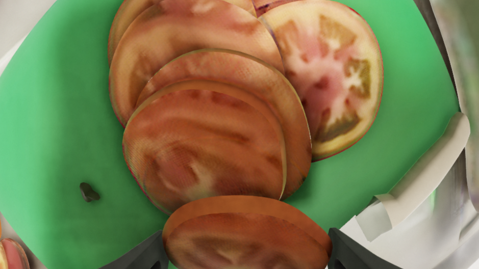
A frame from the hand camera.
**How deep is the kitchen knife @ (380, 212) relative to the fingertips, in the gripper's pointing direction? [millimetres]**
about 15 millimetres

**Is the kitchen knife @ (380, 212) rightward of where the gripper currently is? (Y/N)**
Y

